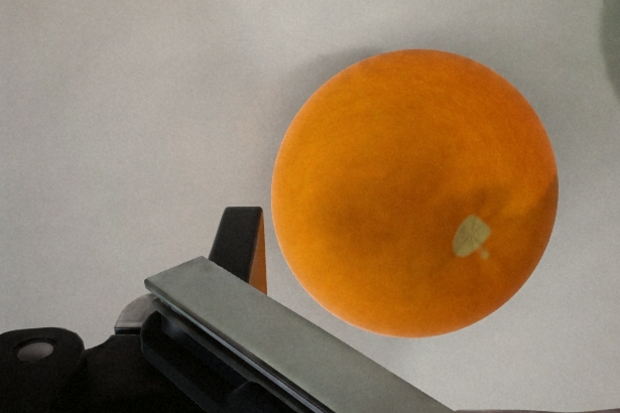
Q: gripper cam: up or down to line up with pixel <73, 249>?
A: Down
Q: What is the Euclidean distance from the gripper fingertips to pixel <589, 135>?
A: Around 4.2 in
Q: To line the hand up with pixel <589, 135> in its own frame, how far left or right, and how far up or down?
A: Right: 2.1 in / down: 0.6 in
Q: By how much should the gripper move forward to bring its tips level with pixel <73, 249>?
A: Around 1.3 in
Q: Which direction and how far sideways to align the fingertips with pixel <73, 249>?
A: Left: 3.8 in
